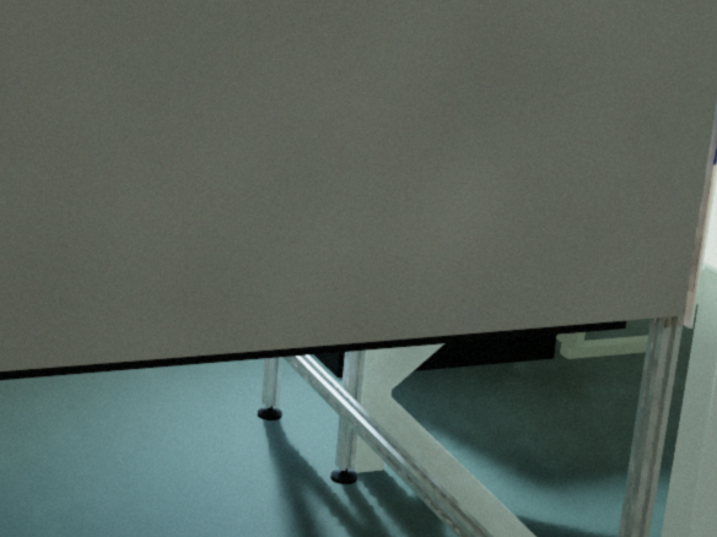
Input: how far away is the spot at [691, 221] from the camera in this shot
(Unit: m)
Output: 2.01 meters.
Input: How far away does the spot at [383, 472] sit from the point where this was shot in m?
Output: Its depth is about 3.21 meters.
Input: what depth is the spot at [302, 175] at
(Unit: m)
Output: 1.77 meters from the camera.
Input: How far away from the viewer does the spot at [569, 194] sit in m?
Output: Looks like 1.93 meters.
